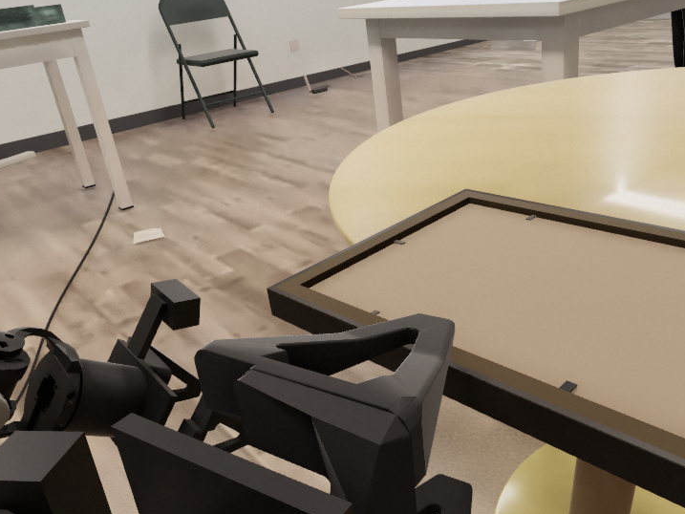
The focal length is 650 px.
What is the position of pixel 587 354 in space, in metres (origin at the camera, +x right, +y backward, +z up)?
(0.089, -0.229, -0.036)

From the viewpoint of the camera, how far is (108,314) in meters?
1.954

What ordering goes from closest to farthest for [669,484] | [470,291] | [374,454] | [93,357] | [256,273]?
[374,454], [669,484], [470,291], [93,357], [256,273]

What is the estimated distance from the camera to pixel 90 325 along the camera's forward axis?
190.8 centimetres

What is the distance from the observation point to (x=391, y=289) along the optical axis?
0.296 m

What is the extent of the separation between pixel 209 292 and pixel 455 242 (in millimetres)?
1729

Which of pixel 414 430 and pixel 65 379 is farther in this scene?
pixel 65 379

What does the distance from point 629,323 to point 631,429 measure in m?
0.067

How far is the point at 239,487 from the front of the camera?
13.0 centimetres

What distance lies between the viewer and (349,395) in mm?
143

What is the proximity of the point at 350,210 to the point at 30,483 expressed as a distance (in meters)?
0.277

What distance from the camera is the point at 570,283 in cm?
27.8

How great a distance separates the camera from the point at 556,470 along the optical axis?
29.50 inches

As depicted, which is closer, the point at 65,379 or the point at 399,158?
the point at 65,379

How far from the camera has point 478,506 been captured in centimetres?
108.9

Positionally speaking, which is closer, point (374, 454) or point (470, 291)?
point (374, 454)

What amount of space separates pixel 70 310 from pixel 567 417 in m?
2.027

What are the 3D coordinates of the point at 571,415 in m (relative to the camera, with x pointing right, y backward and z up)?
(0.071, -0.196, -0.049)

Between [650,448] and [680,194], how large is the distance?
0.831 feet

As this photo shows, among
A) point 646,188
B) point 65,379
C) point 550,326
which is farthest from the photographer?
point 65,379

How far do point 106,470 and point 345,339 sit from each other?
1287 mm

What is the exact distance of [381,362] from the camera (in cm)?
26.0

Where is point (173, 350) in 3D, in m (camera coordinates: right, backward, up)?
(-0.439, -1.714, -0.243)
